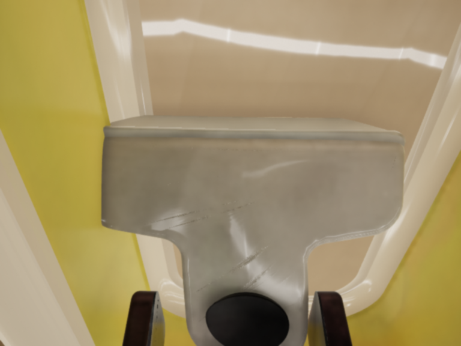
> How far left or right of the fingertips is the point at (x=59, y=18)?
36 mm to the left
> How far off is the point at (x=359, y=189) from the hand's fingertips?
49 mm
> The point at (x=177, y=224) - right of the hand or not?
nope
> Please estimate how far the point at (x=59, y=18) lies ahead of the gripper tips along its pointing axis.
15 mm
